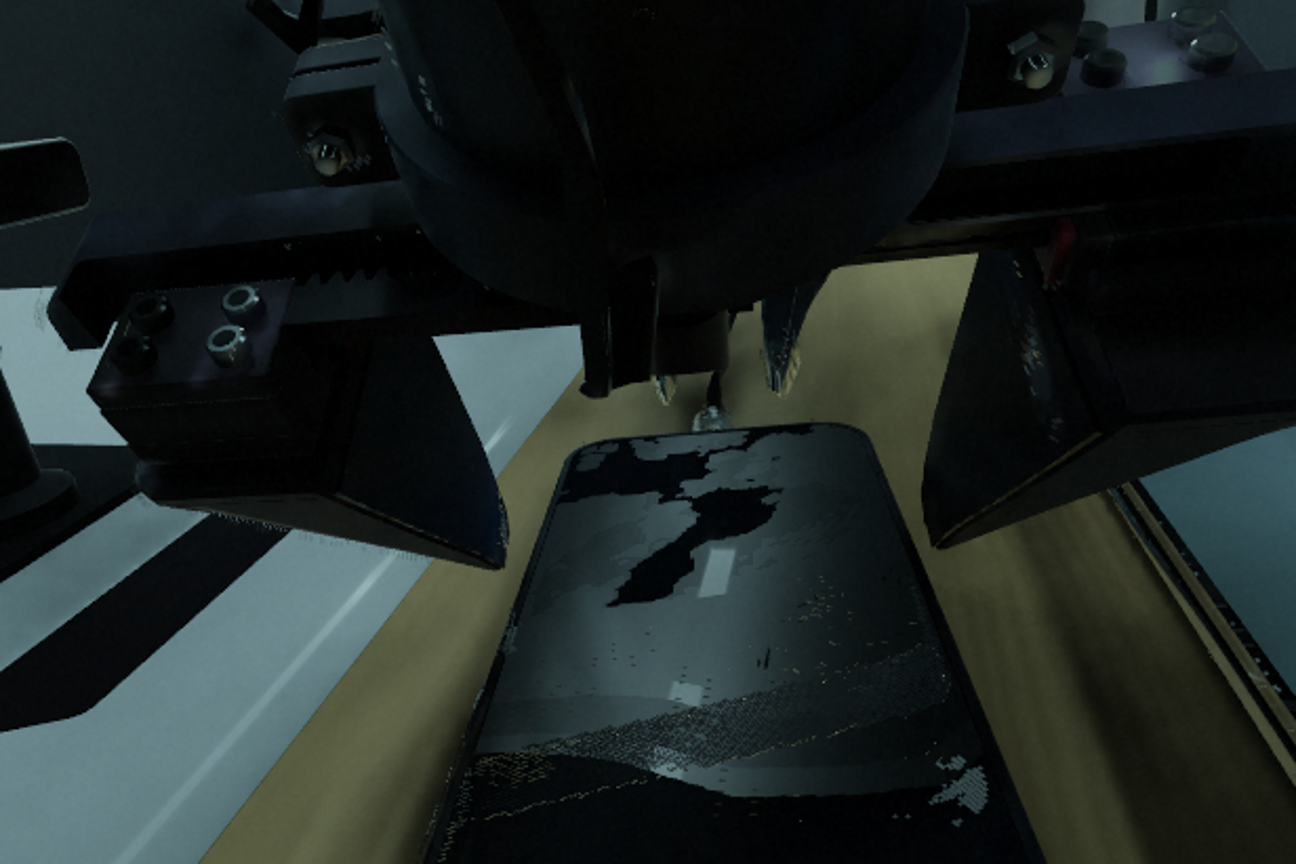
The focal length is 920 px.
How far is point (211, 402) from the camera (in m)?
0.117
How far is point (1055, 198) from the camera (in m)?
0.116
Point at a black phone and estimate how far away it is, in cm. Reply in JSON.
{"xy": [604, 820], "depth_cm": 12.8}
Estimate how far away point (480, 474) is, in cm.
18.1
